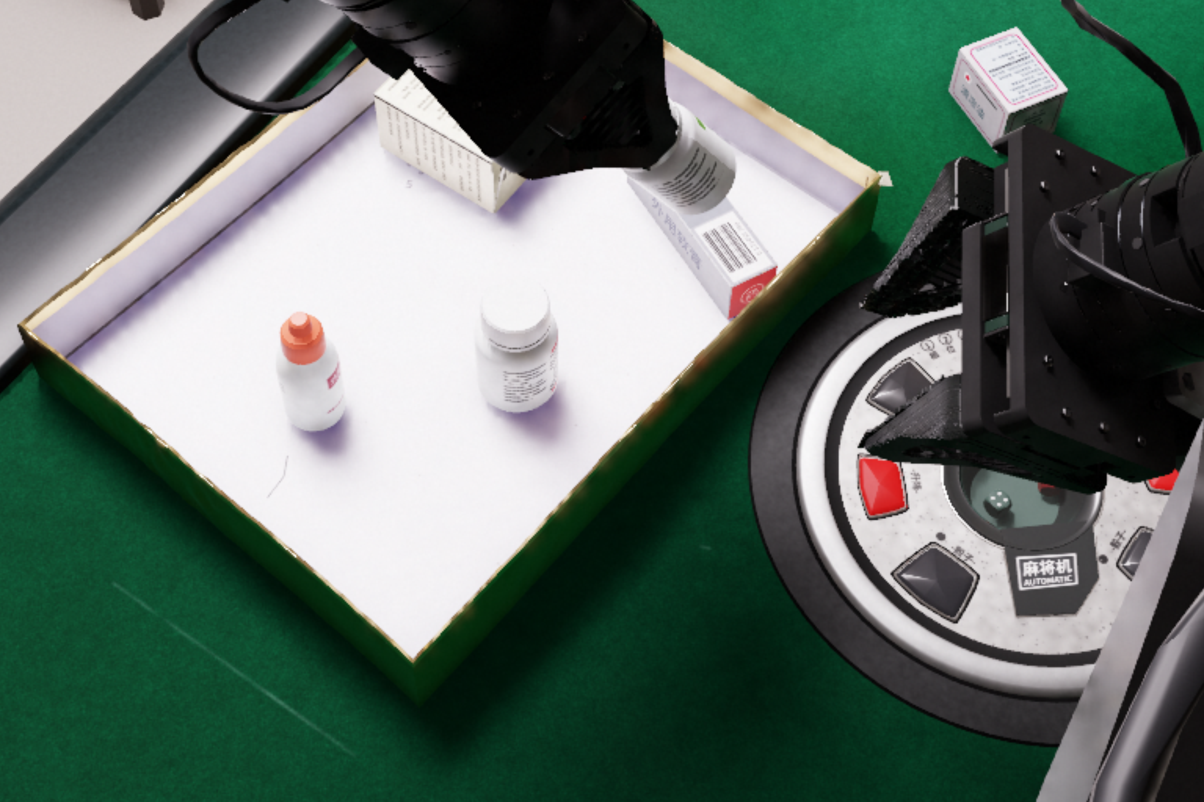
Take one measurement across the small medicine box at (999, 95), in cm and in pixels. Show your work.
Real size ≈ 4.5 cm
Edge pixels: (970, 118), (1044, 61)
Size in the image = √((1044 − 970)² + (118 − 61)²) = 93 px
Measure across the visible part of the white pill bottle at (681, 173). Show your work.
Real size ≈ 3.3 cm
Edge pixels: (661, 200), (714, 131)
Size in the image = √((714 − 661)² + (200 − 131)²) = 87 px
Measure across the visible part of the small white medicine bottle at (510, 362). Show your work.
Real size ≈ 3.6 cm
Edge pixels: (475, 365), (557, 360)
Size in the image = √((557 − 475)² + (365 − 360)²) = 82 px
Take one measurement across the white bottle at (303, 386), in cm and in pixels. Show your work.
Real size ≈ 2.7 cm
Edge pixels: (280, 391), (343, 378)
Size in the image = √((343 − 280)² + (391 − 378)²) = 64 px
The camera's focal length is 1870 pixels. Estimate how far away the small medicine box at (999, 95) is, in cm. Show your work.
Distance from the camera = focal length × real size ÷ size in the image = 1870 × 4.5 ÷ 93 = 90.5 cm
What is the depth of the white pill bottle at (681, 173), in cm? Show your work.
Distance from the camera = focal length × real size ÷ size in the image = 1870 × 3.3 ÷ 87 = 70.9 cm
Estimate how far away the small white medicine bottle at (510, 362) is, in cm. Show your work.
Distance from the camera = focal length × real size ÷ size in the image = 1870 × 3.6 ÷ 82 = 82.1 cm
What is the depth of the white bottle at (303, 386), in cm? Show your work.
Distance from the camera = focal length × real size ÷ size in the image = 1870 × 2.7 ÷ 64 = 78.9 cm
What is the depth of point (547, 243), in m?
0.87
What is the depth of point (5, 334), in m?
0.83
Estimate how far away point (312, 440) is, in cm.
80.9
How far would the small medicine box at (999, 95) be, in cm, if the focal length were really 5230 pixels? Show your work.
Distance from the camera = focal length × real size ÷ size in the image = 5230 × 4.5 ÷ 93 = 253.1 cm
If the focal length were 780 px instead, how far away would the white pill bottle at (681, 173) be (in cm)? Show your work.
Distance from the camera = focal length × real size ÷ size in the image = 780 × 3.3 ÷ 87 = 29.6 cm
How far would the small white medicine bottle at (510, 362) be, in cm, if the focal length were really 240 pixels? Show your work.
Distance from the camera = focal length × real size ÷ size in the image = 240 × 3.6 ÷ 82 = 10.5 cm
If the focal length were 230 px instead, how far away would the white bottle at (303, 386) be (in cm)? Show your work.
Distance from the camera = focal length × real size ÷ size in the image = 230 × 2.7 ÷ 64 = 9.7 cm
